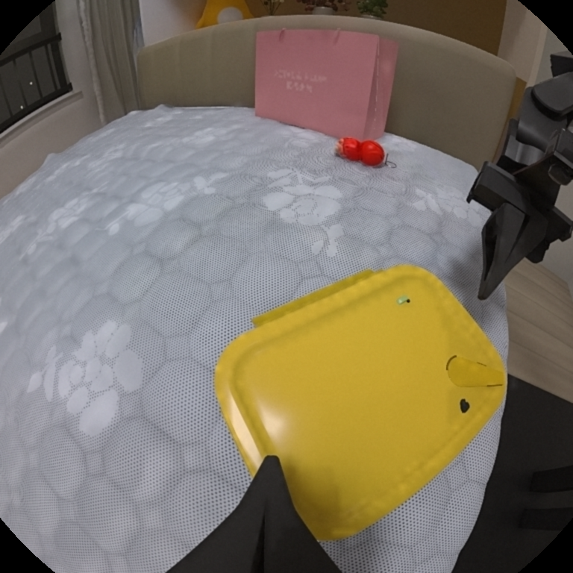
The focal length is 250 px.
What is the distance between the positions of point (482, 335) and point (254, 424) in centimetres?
17.7

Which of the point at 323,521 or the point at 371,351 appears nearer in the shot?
the point at 323,521

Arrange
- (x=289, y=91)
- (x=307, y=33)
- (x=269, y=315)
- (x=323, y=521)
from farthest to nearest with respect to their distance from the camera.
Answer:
(x=289, y=91) → (x=307, y=33) → (x=269, y=315) → (x=323, y=521)

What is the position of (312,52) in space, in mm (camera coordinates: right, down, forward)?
(58, -512, 386)

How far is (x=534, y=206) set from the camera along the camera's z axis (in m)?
0.134

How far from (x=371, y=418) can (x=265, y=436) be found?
0.061 metres

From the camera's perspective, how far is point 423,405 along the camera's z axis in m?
0.130

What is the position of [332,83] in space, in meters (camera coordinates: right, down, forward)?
(0.099, -0.438, 0.418)

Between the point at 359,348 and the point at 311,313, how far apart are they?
3.9cm

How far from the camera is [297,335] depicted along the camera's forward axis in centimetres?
16.1

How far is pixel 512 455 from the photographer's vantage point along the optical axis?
1.030 feet

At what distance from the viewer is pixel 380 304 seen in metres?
0.175

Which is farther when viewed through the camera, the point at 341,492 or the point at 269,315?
the point at 269,315

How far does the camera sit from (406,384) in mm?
139

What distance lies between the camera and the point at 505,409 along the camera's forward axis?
0.384 m

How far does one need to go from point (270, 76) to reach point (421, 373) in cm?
70.3

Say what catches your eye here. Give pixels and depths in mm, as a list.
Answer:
- yellow lunch box lid [348,395]: 137 mm
- red keychain [368,153]: 404 mm
- pink paper shopping bag [312,71]: 422 mm

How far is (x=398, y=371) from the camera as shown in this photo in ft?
0.474
